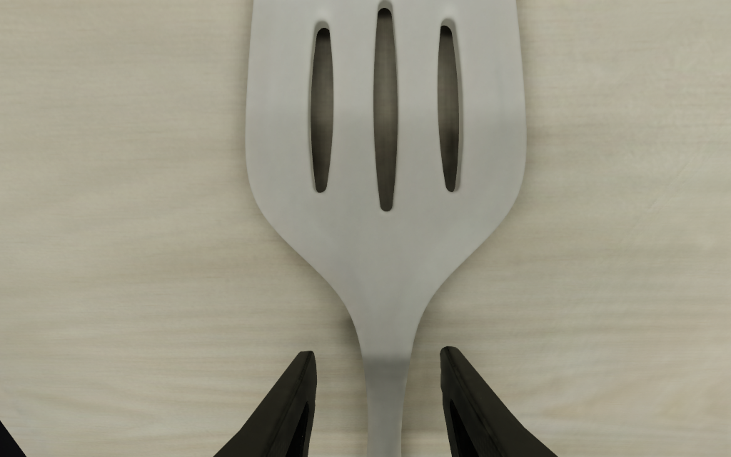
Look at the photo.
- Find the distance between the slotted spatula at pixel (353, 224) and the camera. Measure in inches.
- 3.2 inches
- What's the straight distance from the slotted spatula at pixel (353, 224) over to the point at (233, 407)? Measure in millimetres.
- 127 millimetres
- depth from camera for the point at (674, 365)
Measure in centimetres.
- 12.7 centimetres
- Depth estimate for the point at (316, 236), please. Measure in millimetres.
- 81 millimetres
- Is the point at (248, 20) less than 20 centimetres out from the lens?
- Yes
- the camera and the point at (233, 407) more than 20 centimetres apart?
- No
